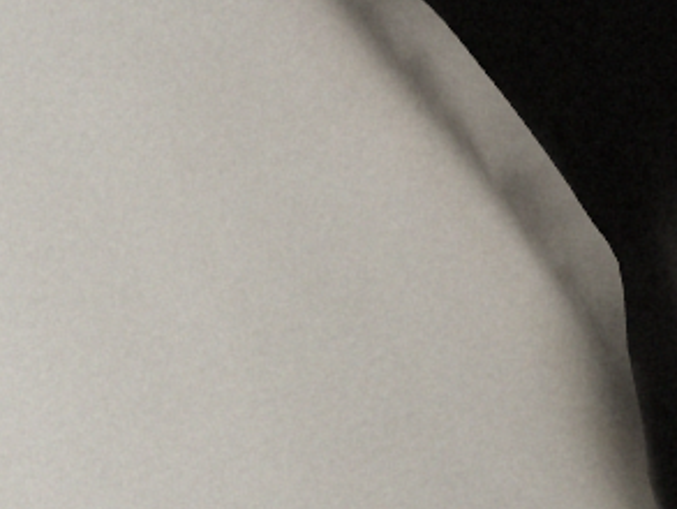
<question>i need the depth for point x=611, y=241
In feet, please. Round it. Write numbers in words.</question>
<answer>five feet</answer>
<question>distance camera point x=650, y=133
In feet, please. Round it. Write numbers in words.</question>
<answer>five feet</answer>
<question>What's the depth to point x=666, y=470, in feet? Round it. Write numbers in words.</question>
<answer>five feet</answer>
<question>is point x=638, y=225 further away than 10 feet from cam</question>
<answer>no</answer>
